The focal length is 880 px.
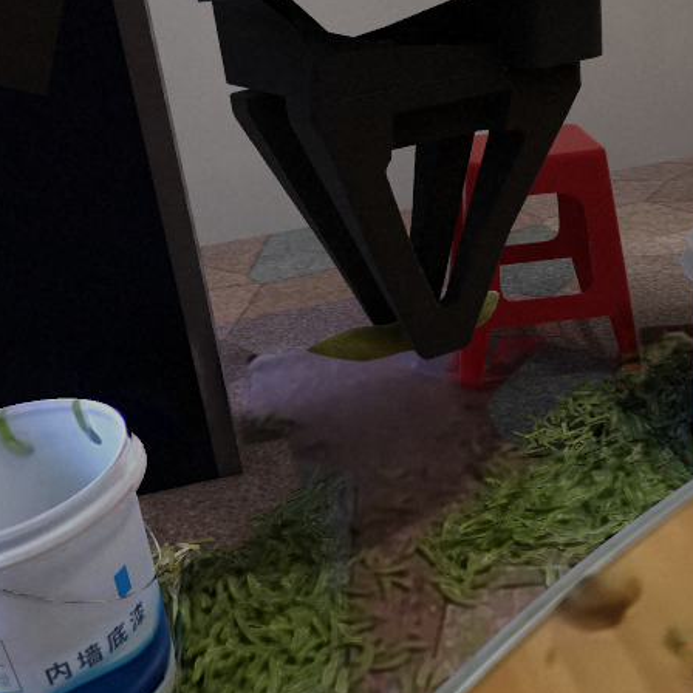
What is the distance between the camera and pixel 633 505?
1.382 metres

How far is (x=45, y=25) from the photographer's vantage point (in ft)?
0.530

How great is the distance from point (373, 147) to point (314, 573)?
1.246m

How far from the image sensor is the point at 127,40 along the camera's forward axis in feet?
4.327

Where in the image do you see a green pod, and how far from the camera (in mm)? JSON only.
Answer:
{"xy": [372, 347], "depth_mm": 232}

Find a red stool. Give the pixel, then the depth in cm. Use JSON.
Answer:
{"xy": [591, 246], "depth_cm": 171.9}

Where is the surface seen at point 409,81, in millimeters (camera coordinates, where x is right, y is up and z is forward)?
(13, 56, 184)

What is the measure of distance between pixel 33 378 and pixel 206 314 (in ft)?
1.021

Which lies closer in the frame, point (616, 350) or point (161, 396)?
point (161, 396)

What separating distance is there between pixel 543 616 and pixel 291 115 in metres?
0.131

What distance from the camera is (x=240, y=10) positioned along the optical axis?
21.2cm

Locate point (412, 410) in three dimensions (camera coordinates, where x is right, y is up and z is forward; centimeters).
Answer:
(13.4, -13.0, 178.7)

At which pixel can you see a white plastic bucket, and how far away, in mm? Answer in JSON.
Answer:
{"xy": [51, 570], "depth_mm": 986}

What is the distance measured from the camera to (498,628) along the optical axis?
1220 mm

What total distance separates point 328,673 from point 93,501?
403 millimetres

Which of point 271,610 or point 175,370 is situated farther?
point 175,370

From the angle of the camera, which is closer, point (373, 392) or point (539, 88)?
point (539, 88)

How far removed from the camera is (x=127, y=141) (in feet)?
4.530

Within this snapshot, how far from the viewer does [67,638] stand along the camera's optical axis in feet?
3.364

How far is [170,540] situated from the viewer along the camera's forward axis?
150.3 cm
